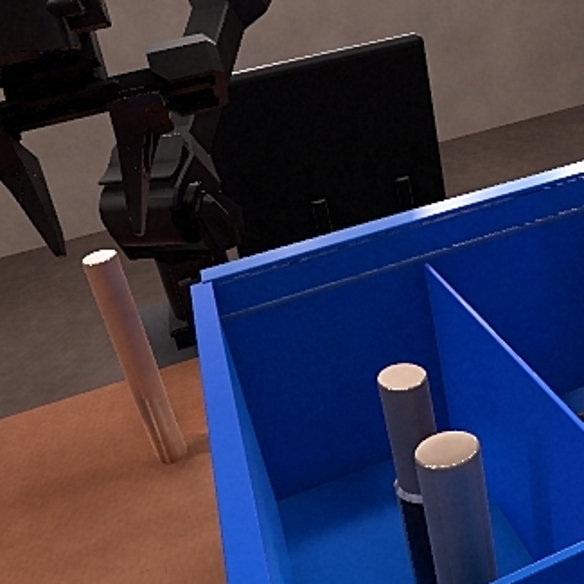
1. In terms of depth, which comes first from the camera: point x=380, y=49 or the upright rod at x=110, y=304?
The upright rod at x=110, y=304.
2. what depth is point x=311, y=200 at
1094 millimetres.
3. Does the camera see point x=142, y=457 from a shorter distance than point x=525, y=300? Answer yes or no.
No.
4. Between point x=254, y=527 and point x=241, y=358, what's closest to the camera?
Point x=254, y=527.
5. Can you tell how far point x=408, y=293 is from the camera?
339 millimetres.
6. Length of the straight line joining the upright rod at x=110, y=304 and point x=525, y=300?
230 millimetres.
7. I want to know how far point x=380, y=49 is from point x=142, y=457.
777 millimetres.
